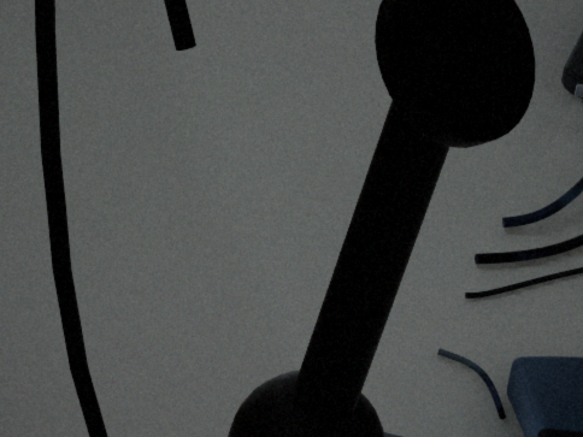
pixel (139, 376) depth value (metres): 1.2
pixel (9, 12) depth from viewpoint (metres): 1.4
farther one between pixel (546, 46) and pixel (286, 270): pixel (546, 46)
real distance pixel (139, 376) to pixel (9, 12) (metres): 0.3
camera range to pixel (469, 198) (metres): 1.3
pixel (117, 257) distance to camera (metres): 1.3
